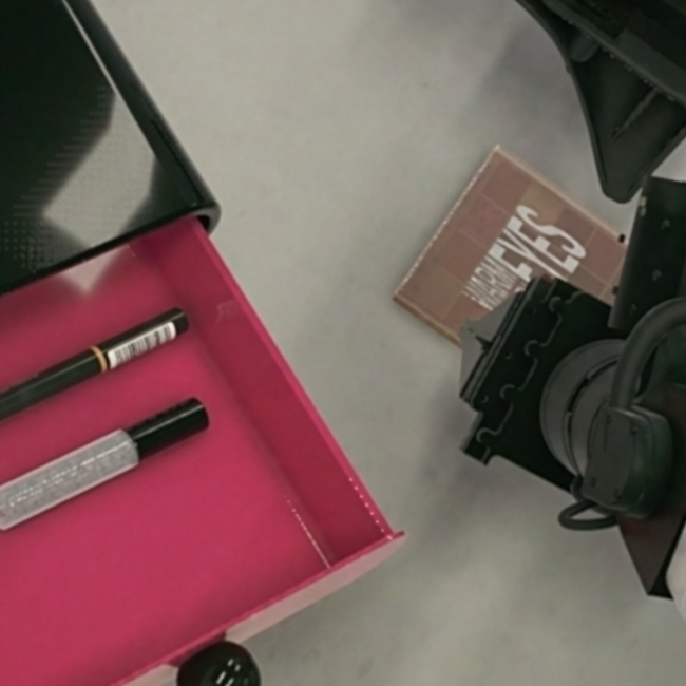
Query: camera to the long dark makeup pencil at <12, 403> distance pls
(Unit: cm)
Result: About 88.2 centimeters.
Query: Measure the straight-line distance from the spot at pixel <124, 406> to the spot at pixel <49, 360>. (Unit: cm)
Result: About 3.3 centimeters.
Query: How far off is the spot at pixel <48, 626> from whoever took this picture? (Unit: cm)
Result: About 86.1 centimeters.
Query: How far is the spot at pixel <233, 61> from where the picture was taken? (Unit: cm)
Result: About 115.2 centimeters.
